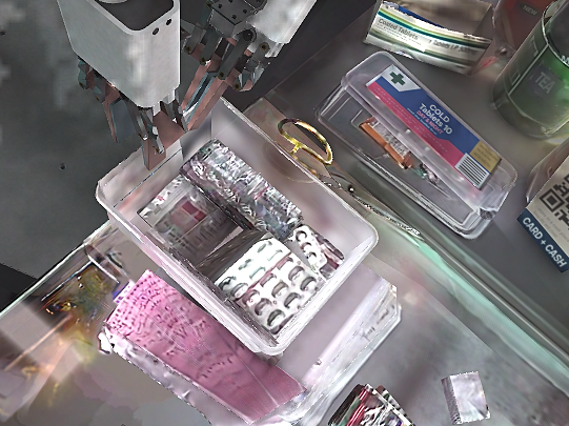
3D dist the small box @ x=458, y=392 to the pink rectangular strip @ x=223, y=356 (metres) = 0.237
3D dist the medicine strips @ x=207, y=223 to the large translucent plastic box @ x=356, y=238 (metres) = 0.155
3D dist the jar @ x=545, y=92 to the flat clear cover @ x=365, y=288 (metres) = 0.316
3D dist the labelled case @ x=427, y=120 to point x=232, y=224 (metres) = 0.270
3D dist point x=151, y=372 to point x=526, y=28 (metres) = 0.628
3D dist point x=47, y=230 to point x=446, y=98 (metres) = 0.638
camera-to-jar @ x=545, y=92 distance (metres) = 0.731
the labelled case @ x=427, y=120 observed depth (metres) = 0.752
